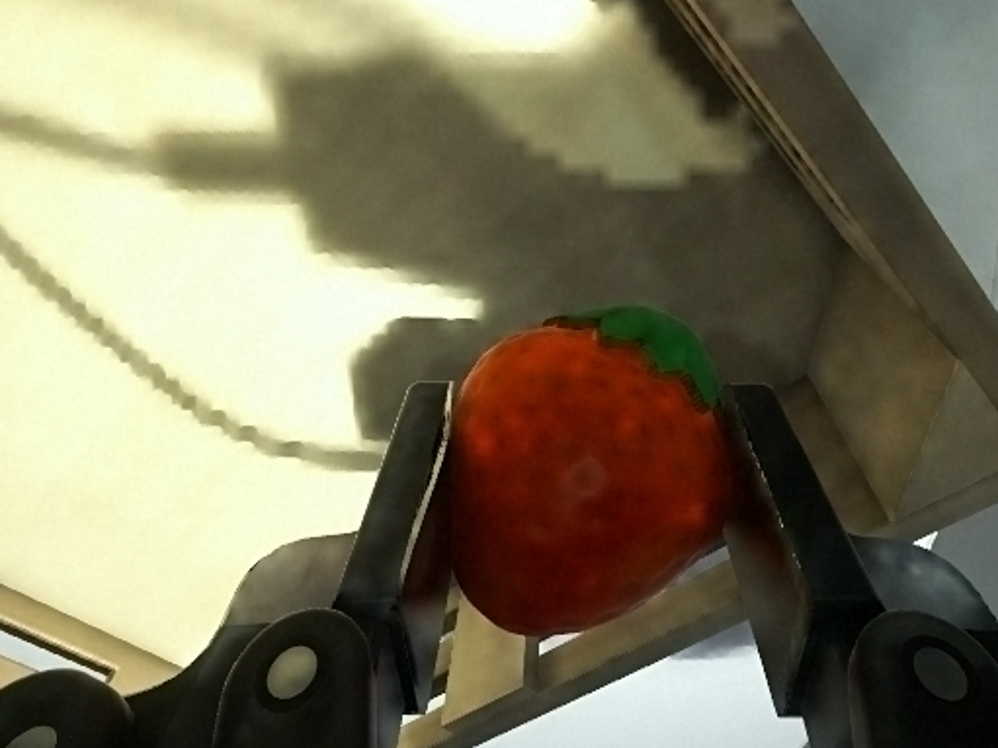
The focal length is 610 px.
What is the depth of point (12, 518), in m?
0.194
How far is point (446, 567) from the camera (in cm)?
7.6
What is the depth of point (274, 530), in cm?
19.5
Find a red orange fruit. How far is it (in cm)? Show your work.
Position in the image: (641, 485)
Edges: (591, 308), (591, 628)
Apparent size = 628 - 308 = 320 px
Real size ≈ 4.1 cm
Depth = focal length · real size / apparent size = 610 · 4.1 / 320 = 7.8 cm
